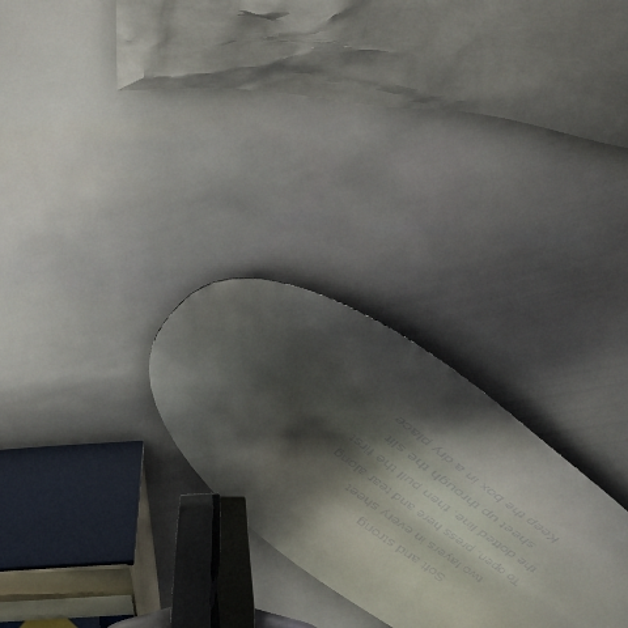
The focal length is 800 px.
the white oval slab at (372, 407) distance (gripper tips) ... 0.048 m
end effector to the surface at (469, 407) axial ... 0.029 m
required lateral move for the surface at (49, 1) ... left
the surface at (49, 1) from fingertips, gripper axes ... left by 0.028 m, up by 0.087 m, forward by 0.034 m
